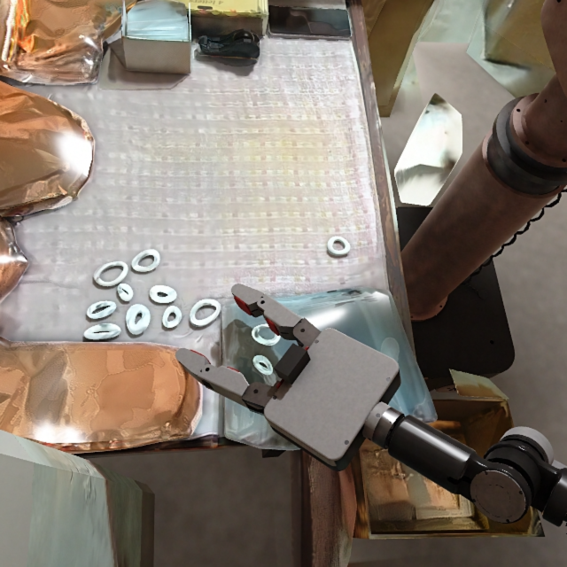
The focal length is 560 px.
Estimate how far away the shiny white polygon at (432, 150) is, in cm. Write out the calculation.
Physical span ≈ 32.9 cm
Edges: (407, 202), (454, 108)
Span in the image = √((454 − 407)² + (202 − 108)²) = 105 px
Depth = focal length × physical span ÷ span in the image = 560 × 32.9 ÷ 105 = 175.5 cm
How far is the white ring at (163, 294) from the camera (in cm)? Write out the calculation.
Physical span ≈ 4.0 cm
Edges: (149, 294), (176, 294)
Span in the image = 176 − 149 = 27 px
Depth = focal length × physical span ÷ span in the image = 560 × 4.0 ÷ 27 = 83.0 cm
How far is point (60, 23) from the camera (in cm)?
100.0
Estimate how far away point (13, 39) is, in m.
0.975
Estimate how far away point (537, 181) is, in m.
0.865
